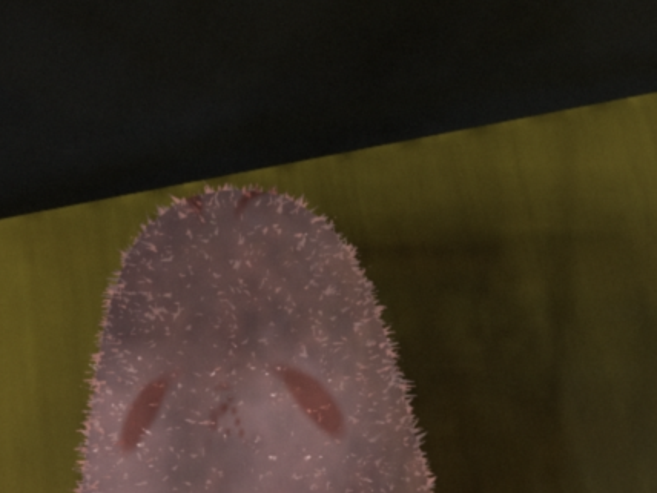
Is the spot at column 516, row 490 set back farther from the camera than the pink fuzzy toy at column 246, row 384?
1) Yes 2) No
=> 1) Yes
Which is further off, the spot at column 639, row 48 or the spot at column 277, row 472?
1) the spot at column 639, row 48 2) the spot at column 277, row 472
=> 1) the spot at column 639, row 48
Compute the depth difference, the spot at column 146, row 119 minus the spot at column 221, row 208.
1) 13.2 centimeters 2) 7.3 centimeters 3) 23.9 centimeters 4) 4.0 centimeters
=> 1) 13.2 centimeters
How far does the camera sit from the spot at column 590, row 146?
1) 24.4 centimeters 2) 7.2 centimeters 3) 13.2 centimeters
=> 1) 24.4 centimeters
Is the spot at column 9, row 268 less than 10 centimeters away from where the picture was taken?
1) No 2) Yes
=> 1) No
